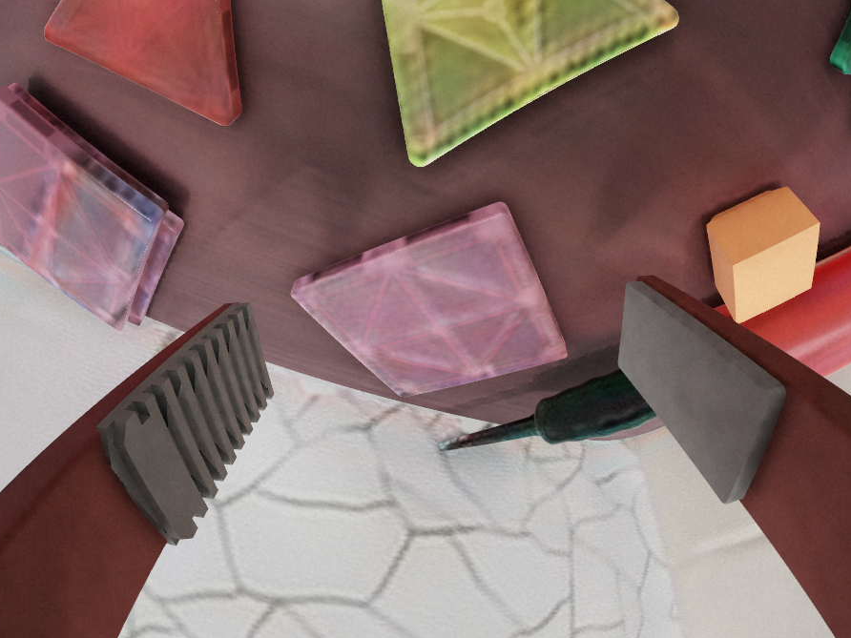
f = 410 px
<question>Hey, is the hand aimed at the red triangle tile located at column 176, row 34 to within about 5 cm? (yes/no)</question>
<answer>No.</answer>
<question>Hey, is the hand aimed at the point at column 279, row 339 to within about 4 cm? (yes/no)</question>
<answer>No.</answer>
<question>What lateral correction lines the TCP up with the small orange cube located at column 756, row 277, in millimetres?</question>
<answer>92 mm to the right, roughly.</answer>
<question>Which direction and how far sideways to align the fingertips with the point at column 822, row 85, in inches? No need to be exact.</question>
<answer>Looks like 4 in to the right.</answer>
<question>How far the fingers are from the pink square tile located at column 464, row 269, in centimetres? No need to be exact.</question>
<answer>I estimate 5 cm.</answer>
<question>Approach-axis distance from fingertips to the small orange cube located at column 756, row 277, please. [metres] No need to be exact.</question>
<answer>Approx. 0.02 m.</answer>
